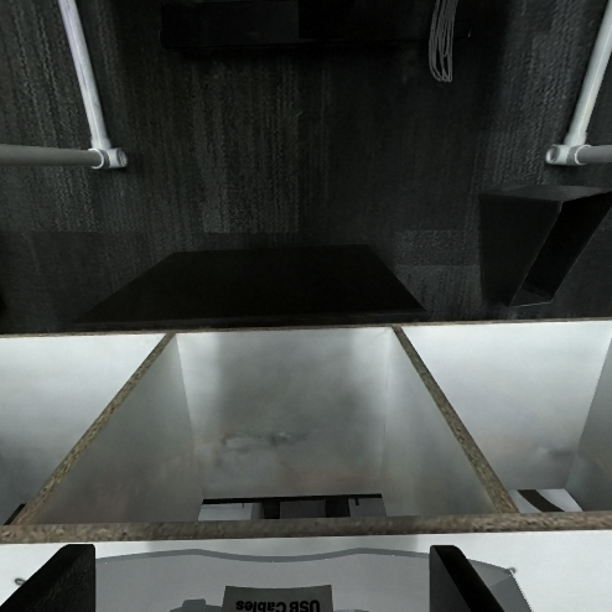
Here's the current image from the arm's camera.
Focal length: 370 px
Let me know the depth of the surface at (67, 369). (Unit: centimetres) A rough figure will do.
51 centimetres

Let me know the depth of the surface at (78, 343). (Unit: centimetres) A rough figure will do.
49 centimetres

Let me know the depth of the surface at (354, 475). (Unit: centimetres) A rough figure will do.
58 centimetres

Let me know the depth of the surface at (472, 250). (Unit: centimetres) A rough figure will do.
96 centimetres

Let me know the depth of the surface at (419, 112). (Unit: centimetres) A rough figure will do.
85 centimetres

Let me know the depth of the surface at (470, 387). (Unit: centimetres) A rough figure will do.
53 centimetres

